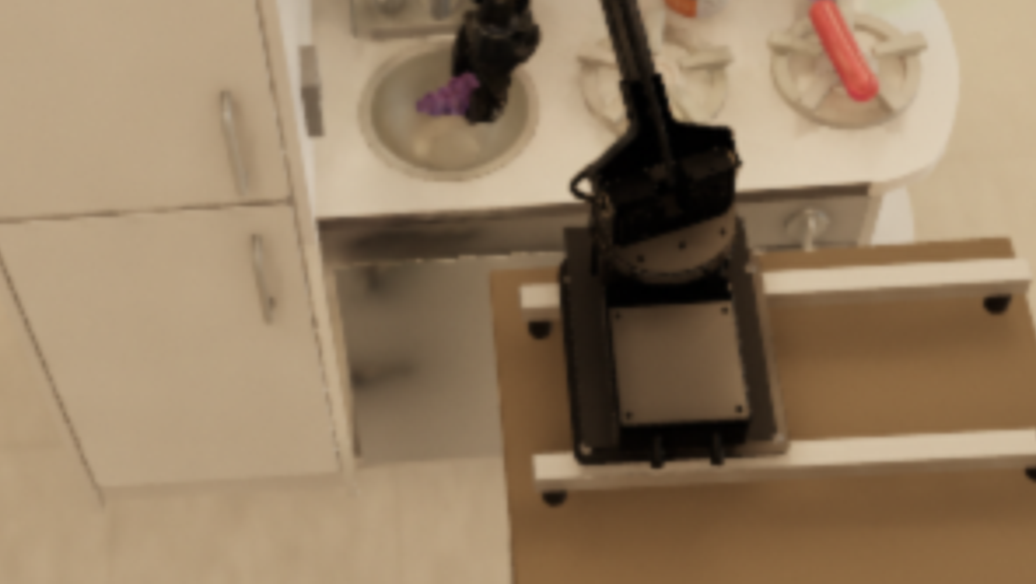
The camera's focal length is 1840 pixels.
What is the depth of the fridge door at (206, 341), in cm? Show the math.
Actual size ≈ 25.6 cm
Opposite edges: (42, 353), (314, 334)
Size in pixels = √((314 − 42)² + (353 − 334)²) = 273 px
Depth = focal length × actual size ÷ size in pixels = 1840 × 25.6 ÷ 273 = 172.5 cm
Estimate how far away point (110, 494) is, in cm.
200.2
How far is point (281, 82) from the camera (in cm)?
141.5
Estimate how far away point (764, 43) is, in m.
1.663
